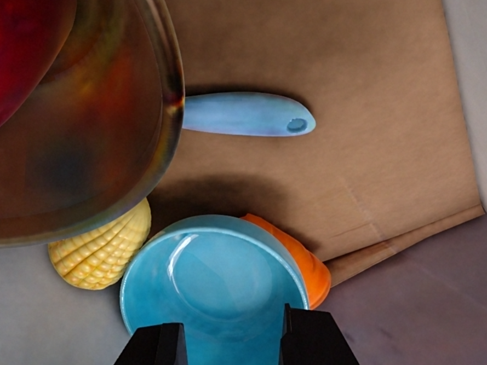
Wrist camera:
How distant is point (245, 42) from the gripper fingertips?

Around 76 mm, I'd say.

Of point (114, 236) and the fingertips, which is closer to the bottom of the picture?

The fingertips are nearer the bottom of the picture than point (114, 236).

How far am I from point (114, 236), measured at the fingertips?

Estimated at 62 mm.

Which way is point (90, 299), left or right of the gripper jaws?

Hmm, left.

